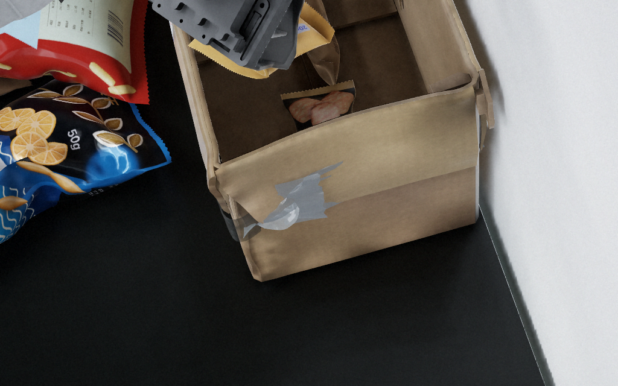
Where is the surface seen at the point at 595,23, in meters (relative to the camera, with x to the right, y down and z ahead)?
(0.154, -0.091, 1.197)

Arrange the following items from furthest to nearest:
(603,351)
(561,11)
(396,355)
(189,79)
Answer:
(396,355), (189,79), (603,351), (561,11)

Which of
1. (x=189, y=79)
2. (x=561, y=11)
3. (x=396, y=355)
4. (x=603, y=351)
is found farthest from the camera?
(x=396, y=355)

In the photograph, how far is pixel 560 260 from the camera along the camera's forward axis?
1.461 meters

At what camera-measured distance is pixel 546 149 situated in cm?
141.0

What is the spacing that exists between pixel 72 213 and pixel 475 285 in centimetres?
30.5

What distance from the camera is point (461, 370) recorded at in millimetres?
1596

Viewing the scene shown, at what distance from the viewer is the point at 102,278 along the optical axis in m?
1.641

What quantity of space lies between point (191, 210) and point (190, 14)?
313 mm

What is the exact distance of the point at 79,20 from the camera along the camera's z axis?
1664 millimetres

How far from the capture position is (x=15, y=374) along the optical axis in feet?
5.275

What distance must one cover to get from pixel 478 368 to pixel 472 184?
0.132 metres

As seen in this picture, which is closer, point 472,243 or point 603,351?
point 603,351

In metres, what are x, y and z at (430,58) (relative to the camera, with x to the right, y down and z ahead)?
(0.089, -0.099, 1.638)

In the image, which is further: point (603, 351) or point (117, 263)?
point (117, 263)

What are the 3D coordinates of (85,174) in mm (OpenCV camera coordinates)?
(-163, -13, 1626)

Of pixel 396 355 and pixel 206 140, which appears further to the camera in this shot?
pixel 396 355

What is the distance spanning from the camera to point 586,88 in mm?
1259

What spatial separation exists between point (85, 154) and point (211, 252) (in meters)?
0.118

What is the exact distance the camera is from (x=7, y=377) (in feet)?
5.272

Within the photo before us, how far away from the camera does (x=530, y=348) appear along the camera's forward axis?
160.2 centimetres

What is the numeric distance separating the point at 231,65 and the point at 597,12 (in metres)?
0.324

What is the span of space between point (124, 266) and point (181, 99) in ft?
0.483
